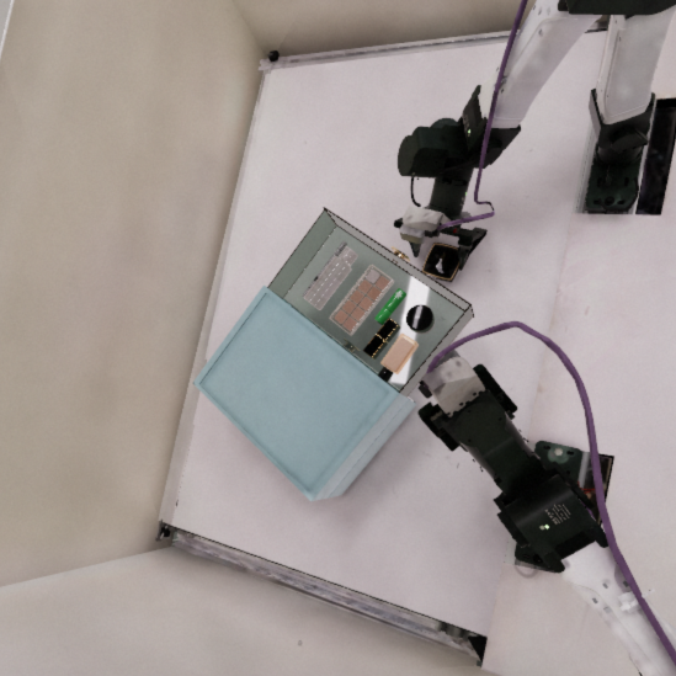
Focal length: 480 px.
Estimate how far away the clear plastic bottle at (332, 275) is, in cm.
85.7
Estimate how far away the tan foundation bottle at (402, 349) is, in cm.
81.7
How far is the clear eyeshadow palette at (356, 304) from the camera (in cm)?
85.7
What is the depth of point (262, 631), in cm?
80.4
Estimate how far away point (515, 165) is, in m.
0.899
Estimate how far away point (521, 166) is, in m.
0.894
